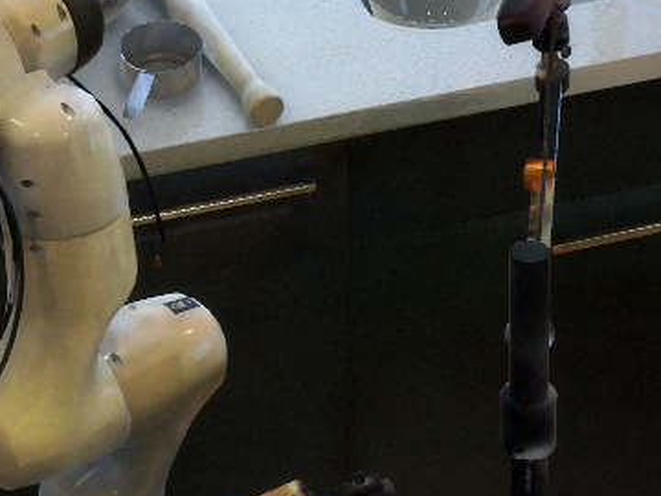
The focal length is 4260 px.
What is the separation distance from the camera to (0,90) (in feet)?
11.625

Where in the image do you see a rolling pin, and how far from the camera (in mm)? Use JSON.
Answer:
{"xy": [217, 50], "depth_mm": 4365}

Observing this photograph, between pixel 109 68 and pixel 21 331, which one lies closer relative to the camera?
pixel 21 331

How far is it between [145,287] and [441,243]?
326 mm

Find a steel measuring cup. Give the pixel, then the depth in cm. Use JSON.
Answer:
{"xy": [168, 59], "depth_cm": 440.1}

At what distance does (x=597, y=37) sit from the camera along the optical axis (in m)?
4.430

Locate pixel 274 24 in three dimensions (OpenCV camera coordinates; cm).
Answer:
(-5.9, -23.3, 444.8)

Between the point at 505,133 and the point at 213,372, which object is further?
the point at 505,133

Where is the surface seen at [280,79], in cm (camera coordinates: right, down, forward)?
(-5.2, -17.3, 437.8)

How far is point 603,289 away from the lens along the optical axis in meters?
4.631

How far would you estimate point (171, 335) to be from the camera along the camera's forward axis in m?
3.695

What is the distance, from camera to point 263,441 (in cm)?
462.0

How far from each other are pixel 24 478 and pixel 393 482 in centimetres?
113.2

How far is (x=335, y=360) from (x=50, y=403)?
981mm

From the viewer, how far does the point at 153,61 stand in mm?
4399

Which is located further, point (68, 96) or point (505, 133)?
point (505, 133)

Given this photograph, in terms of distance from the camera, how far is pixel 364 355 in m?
4.589

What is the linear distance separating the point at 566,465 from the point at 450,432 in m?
0.164

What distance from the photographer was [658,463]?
4.832 metres
